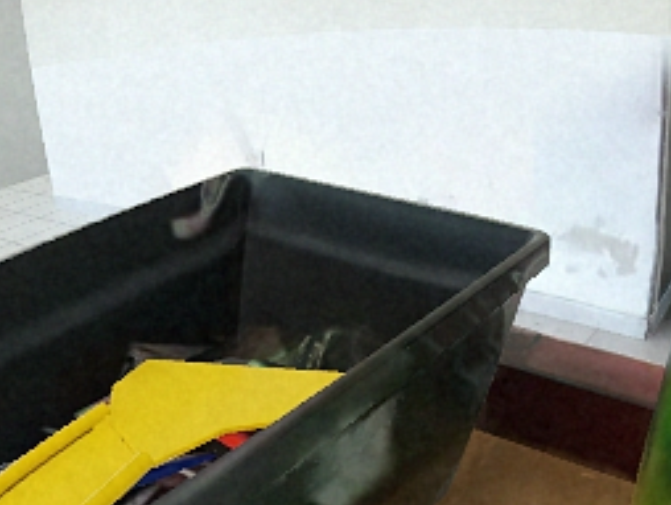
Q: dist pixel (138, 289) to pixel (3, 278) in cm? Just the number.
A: 5.9
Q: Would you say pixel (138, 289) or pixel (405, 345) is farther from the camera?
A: pixel (138, 289)
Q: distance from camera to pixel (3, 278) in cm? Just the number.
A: 23.1
